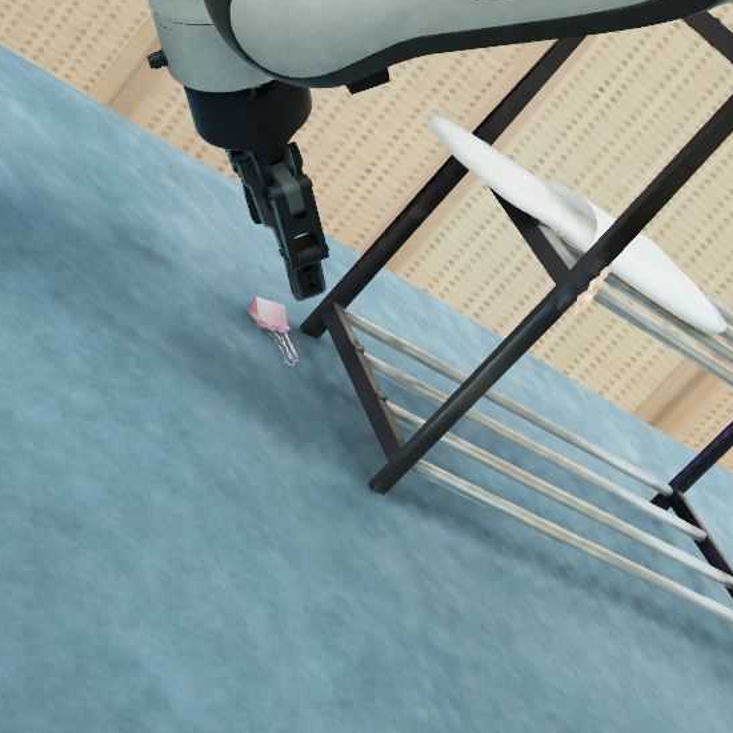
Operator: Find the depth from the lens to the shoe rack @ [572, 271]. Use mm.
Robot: 856
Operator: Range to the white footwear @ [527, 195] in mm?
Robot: 908
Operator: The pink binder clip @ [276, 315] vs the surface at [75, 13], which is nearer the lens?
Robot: pink binder clip @ [276, 315]
